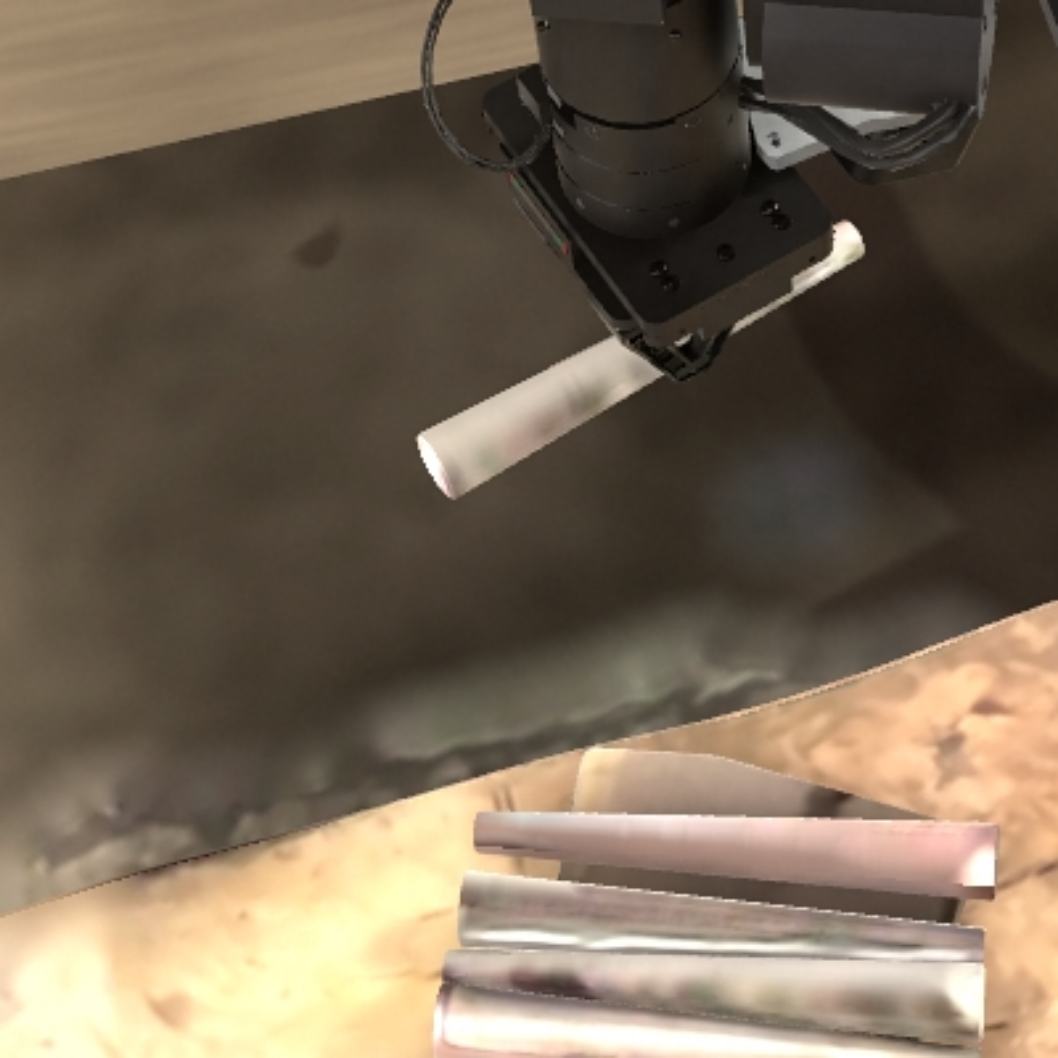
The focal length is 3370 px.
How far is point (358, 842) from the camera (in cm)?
108.3
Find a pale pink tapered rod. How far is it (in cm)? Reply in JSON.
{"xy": [966, 876], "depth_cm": 100.5}
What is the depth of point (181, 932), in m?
1.078
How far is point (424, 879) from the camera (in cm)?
107.3
